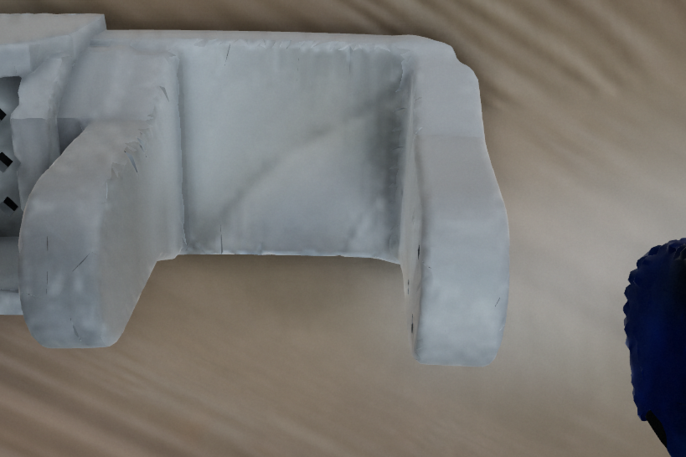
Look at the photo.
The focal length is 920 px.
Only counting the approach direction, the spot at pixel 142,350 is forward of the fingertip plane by 0.036m.
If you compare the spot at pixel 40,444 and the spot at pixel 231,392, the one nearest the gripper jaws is the spot at pixel 231,392.
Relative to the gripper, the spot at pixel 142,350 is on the left.
